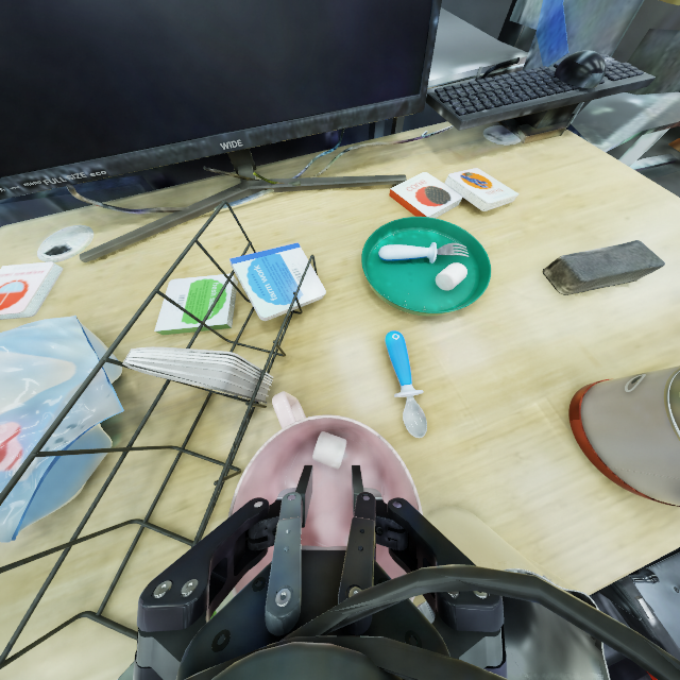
the blue handled utensil at (409, 417) to the black wire rack at (46, 583) straight line ... 0.321 meters
farther target (the black wire rack at (46, 583), the keyboard at (509, 102)) ... the keyboard
the blue handled utensil at (409, 417) z distance from camera ... 0.231 meters
